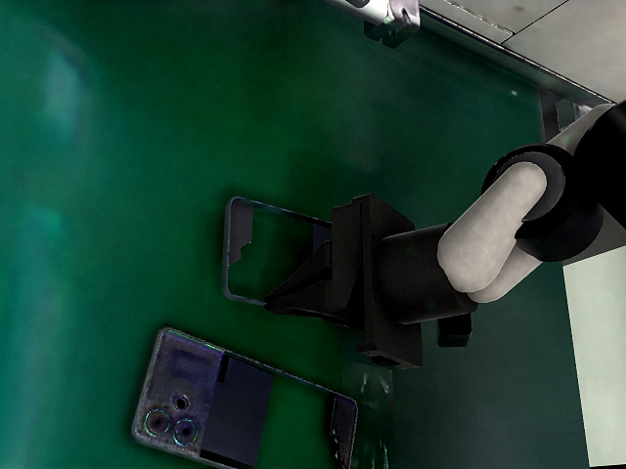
In camera coordinates, pixel (276, 331) has a depth of 21.6 inches.
Seen from the camera, pixel (514, 139) lies at a depth of 31.4 inches.
Straight-line distance, pixel (269, 291) to pixel (42, 197): 6.9 inches.
From pixel (319, 261) to pixel (514, 139) it is 15.7 inches.
